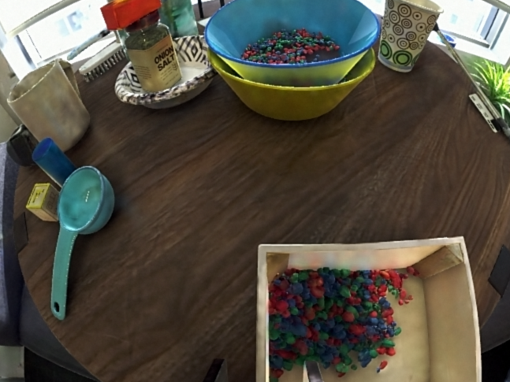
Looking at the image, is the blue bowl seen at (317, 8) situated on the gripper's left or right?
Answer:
Right.
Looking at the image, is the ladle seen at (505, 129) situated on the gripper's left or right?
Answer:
Right.
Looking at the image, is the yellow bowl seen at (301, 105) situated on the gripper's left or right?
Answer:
Right.
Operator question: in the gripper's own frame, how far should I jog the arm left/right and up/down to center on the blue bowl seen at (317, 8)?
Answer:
Right by 2.2 inches; up by 13.6 inches.
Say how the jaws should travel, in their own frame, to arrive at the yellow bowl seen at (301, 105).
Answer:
Right by 1.1 inches; up by 7.5 inches; forward by 3.0 inches.
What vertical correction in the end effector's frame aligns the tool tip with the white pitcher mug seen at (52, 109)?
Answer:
Up by 8.0 inches.
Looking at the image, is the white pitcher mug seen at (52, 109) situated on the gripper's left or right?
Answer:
Left.
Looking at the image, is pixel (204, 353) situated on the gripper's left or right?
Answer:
Left.
